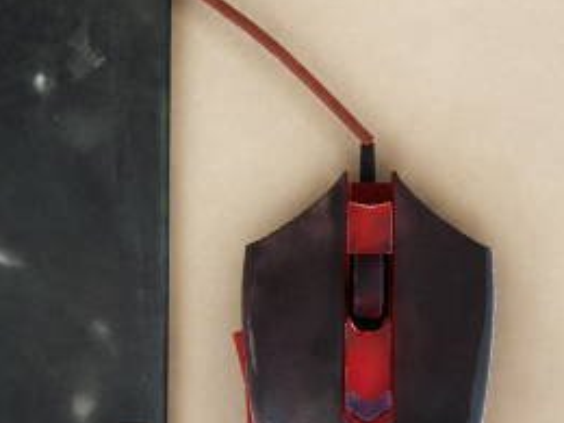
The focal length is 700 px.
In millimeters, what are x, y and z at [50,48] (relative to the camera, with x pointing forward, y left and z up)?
(202, 63, 46)

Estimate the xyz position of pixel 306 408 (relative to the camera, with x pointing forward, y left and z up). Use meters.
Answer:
(0.177, -0.007, -0.048)

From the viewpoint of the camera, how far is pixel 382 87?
196mm

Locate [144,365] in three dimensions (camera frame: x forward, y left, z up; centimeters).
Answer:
(21.4, 3.9, -4.4)

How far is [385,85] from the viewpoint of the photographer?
19.5 cm

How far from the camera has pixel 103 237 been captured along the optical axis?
8.22 inches

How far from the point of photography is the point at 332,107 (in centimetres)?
18.8

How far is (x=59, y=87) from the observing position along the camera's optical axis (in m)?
0.203

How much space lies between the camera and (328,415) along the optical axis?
0.175 m

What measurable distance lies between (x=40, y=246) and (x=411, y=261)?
0.351ft

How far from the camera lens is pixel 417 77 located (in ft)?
0.636

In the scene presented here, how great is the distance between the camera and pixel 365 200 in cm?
18.7

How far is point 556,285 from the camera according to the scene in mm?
199
